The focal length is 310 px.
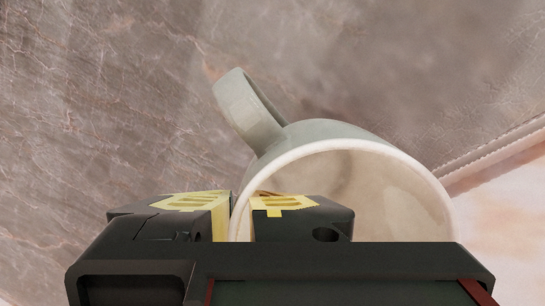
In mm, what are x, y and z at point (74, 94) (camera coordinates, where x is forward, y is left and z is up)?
(250, 163, 48)

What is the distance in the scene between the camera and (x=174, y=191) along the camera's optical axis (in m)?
0.291

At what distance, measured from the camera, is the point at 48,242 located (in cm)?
34.0

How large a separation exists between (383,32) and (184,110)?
0.156 m

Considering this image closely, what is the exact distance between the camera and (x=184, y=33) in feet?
0.723

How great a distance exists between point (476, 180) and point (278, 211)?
0.968 ft

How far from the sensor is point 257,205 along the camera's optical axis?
0.086 m

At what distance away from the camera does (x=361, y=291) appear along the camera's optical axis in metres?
0.048

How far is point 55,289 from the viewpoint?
0.381 metres

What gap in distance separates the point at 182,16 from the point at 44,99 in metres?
0.143

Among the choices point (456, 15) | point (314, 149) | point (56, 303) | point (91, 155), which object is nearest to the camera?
point (314, 149)

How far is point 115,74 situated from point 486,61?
266 mm

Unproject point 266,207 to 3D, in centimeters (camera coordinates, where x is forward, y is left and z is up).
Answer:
(8.2, 0.2, -1.4)

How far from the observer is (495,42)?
0.211 m

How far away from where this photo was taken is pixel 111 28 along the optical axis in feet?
0.729

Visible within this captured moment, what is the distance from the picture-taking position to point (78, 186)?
29.7 cm

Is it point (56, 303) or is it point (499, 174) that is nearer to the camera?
point (499, 174)

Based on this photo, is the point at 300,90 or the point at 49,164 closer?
the point at 300,90

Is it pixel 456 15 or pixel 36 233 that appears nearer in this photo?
pixel 456 15

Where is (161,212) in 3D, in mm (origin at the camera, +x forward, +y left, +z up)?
(72, 26, -14)

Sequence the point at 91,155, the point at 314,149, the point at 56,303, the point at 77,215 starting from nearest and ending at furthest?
the point at 314,149 → the point at 91,155 → the point at 77,215 → the point at 56,303

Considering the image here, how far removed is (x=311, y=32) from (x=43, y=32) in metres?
0.199

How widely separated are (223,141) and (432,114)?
0.528 feet
